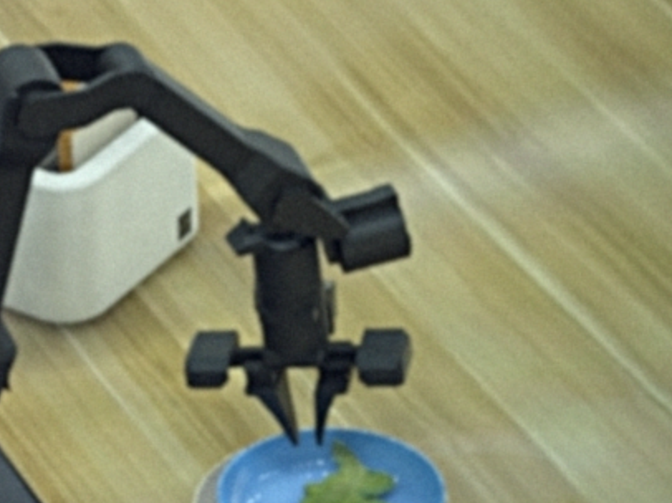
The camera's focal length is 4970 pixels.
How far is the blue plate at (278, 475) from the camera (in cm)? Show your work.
Physical size ≈ 19.1 cm
Edges: (218, 501), (444, 501)
Apparent size = 444 - 218 = 226 px
Depth = focal length * physical size / apparent size = 4970 * 19.1 / 226 = 420.0 cm
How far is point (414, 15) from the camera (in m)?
4.944
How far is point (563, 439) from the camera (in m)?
4.331
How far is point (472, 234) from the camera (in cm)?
460.8
